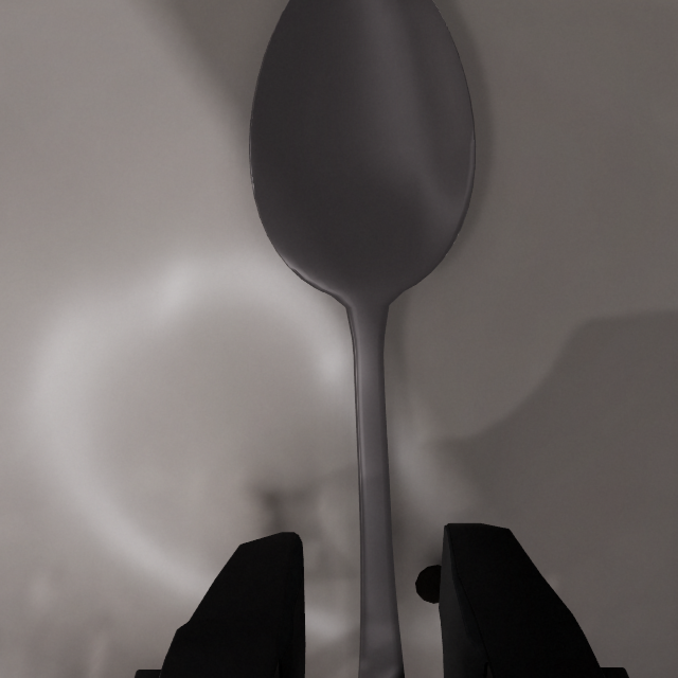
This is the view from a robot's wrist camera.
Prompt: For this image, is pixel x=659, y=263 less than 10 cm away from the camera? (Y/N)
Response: N

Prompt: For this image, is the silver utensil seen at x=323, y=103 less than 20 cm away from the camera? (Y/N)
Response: Y

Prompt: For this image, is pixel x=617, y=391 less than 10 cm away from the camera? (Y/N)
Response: N

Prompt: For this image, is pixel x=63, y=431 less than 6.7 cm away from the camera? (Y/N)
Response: N

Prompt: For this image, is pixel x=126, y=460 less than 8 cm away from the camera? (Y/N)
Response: N

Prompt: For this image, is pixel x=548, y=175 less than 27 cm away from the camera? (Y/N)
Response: Y

